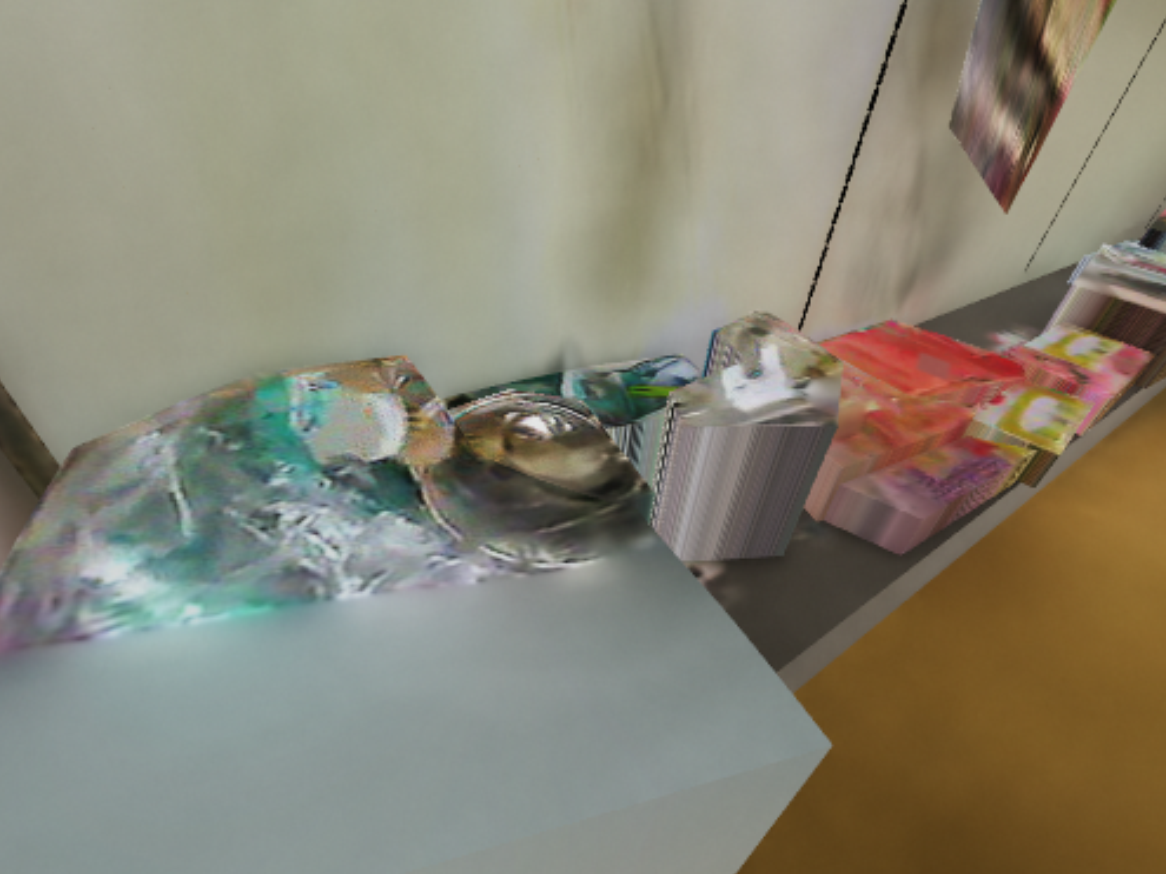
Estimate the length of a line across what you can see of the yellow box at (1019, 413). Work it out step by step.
True span ≈ 11.5 cm
Edges: (996, 396), (1064, 447)
Apparent span = √((1064 − 996)² + (447 − 396)²) = 85 px
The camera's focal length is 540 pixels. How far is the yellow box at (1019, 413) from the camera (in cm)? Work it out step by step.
Depth = focal length × true span / apparent span = 540 × 11.5 / 85 = 73.1 cm
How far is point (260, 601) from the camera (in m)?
0.28
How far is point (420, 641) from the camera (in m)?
0.27
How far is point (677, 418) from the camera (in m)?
0.49
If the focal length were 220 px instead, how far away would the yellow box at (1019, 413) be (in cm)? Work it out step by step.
Depth = focal length × true span / apparent span = 220 × 11.5 / 85 = 29.8 cm
